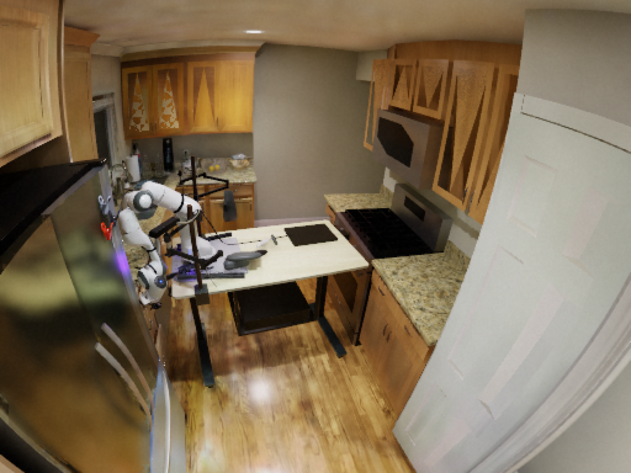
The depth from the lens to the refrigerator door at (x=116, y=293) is 1.0 m.
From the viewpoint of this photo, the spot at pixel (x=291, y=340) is 2.5 m away.
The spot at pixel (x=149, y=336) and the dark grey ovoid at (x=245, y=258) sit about 0.7 m from each other.
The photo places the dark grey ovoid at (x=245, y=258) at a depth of 1.8 m.
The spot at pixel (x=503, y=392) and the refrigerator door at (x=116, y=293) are 1.5 m apart.
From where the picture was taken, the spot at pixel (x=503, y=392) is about 1.0 m away.
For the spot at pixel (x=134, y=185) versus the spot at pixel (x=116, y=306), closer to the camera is the spot at pixel (x=116, y=306).
